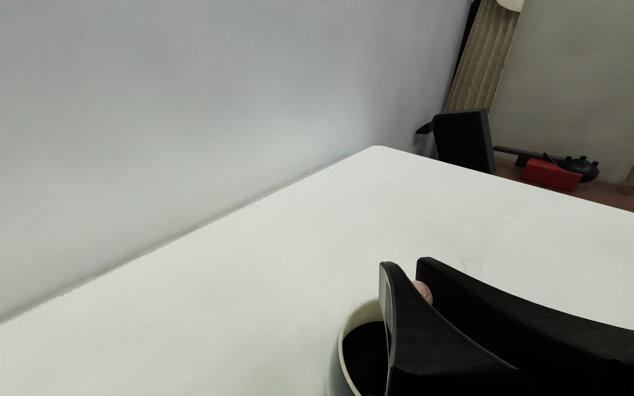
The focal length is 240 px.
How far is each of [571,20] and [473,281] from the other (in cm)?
116.5

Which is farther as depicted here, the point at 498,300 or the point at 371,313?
the point at 371,313

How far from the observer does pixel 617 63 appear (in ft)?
2.390

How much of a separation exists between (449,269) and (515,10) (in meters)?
1.107

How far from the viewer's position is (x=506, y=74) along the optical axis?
91.2cm

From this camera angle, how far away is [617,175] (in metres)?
0.818

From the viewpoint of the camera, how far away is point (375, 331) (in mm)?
198

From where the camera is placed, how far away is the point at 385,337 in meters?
0.194

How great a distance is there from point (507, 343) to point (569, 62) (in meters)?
1.177

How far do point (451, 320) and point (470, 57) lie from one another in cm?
116.6

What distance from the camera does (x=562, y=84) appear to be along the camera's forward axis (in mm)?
823

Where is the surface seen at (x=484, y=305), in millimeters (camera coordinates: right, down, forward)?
(48, 31, 69)

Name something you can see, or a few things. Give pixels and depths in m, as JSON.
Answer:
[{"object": "red box", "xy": [563, 178], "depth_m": 0.775}, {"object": "dark grey bar", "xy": [522, 158], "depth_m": 0.877}]

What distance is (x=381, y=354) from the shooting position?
7.24 inches

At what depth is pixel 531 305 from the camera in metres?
0.067

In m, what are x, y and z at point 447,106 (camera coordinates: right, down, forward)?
(0.568, -0.400, 1.048)

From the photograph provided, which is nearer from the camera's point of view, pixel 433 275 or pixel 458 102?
pixel 433 275

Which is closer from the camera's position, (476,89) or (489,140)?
(489,140)
